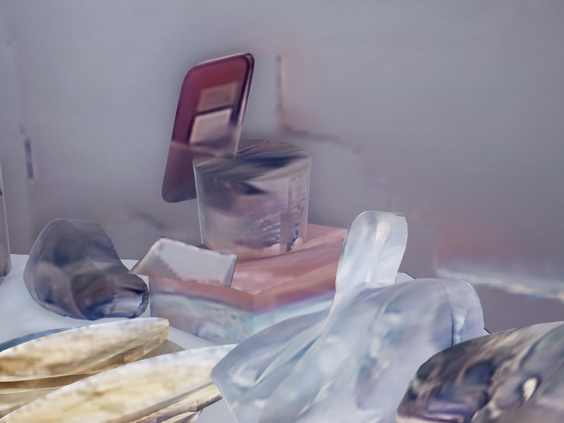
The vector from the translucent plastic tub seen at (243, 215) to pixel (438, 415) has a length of 13 inches.
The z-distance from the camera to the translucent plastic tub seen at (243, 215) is 38 inches.
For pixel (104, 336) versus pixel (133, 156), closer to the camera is pixel (104, 336).
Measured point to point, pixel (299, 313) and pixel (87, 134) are 10 inches apart.
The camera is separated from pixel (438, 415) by 26 inches.
